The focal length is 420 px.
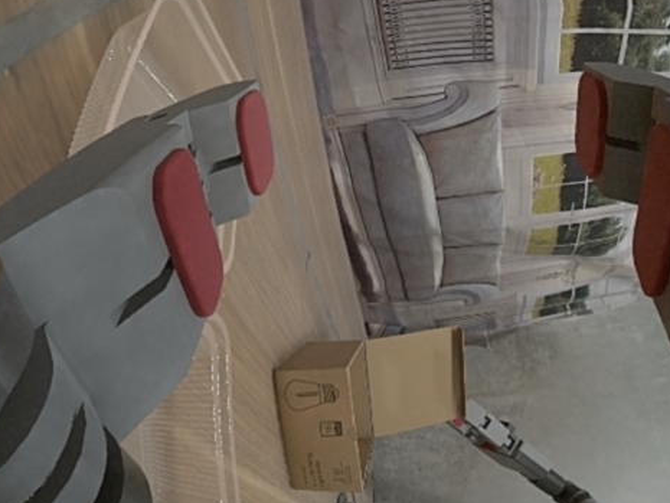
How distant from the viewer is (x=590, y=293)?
1.13m

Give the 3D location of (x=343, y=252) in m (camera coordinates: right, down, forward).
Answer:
(0.020, 0.003, 0.993)

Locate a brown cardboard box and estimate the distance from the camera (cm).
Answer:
(326, 412), 43.3 cm

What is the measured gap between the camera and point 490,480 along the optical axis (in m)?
1.05

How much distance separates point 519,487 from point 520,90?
1070 millimetres

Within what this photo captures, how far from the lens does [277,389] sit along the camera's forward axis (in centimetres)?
44.4

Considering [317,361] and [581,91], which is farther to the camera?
[317,361]

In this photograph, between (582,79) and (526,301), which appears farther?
(526,301)

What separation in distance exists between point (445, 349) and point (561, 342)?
93.7 centimetres

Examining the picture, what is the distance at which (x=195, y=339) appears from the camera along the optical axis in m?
0.07

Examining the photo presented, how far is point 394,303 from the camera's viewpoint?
1189 millimetres

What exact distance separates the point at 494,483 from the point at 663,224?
1263 mm

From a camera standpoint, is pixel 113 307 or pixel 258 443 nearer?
pixel 113 307

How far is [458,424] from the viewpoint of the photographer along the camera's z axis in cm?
75.6

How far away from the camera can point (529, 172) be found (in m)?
0.79

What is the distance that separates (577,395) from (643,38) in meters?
1.09

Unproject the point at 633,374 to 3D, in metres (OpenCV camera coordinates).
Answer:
(0.986, 0.453, 1.134)

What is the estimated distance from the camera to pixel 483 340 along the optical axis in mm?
1278
